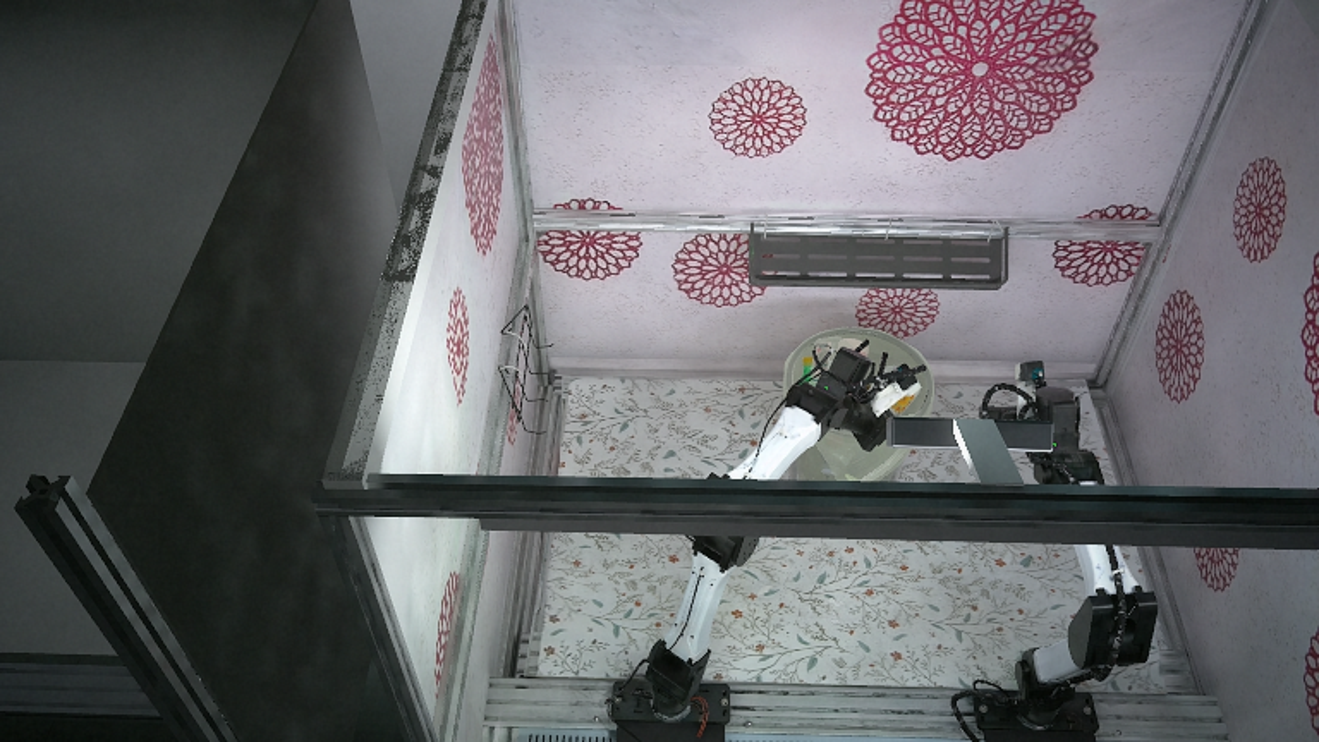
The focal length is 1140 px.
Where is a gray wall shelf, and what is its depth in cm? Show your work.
Location: (899, 265)
Opposite edges: (748, 254), (1007, 259)
Size in pixels = √((1007 − 748)² + (259 − 254)²) = 259 px
Actual size ≈ 48.9 cm
Distance = focal length × actual size ÷ size in pixels = 1140 × 48.9 ÷ 259 = 215.2 cm
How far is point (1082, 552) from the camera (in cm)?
161.7
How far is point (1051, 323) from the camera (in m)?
2.370
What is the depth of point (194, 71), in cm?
197.2
